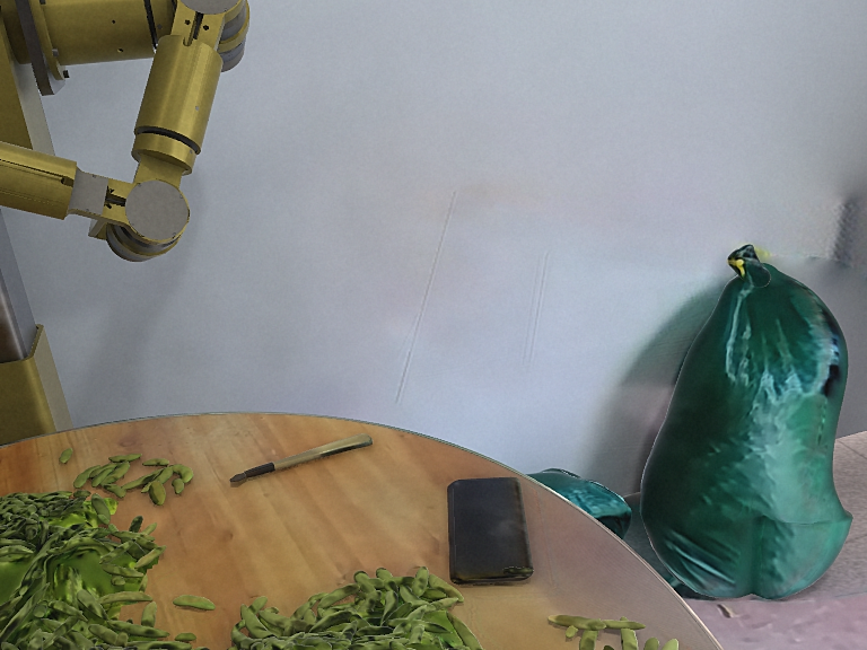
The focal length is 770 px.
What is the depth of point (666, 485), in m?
1.646
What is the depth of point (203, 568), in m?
0.789
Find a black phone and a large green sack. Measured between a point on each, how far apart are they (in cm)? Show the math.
Black phone: pixel (496, 541), depth ≈ 78.6 cm
Large green sack: pixel (767, 353), depth ≈ 169.7 cm
Offset across the image ≈ 68.8 cm
Depth offset = 169.7 − 78.6 = 91.1 cm
Distance = √(offset across the image² + depth offset²) = √(68.8² + 91.1²) = 114.2 cm
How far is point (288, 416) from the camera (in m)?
1.055
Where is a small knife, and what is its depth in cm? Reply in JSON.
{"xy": [342, 446], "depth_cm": 96.5}
